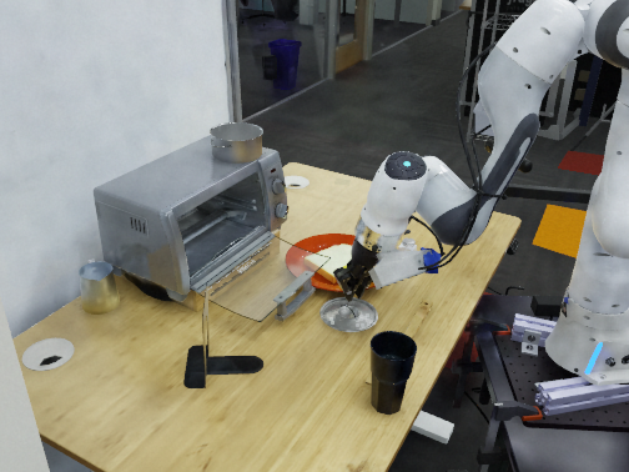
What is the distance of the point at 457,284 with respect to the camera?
1.42 m

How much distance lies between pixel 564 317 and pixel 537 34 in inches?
22.19

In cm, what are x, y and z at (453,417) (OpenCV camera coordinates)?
(49.2, 64.2, 217.8)

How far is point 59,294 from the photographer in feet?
4.39

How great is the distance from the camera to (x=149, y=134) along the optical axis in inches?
58.63

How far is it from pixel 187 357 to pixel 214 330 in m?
0.10

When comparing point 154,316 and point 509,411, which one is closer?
point 509,411

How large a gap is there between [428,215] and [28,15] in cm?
81.3

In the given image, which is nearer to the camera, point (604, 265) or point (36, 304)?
point (604, 265)

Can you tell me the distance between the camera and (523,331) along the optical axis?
135.3 cm

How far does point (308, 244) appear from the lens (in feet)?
4.99

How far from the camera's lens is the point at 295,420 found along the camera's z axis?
3.411 feet

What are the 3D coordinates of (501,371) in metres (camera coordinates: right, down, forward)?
(0.394, 0.286, 1.303)

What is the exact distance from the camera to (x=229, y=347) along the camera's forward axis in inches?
47.12

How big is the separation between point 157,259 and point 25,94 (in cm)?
39.4

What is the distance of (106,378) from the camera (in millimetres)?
1110

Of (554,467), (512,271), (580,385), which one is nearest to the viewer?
(554,467)
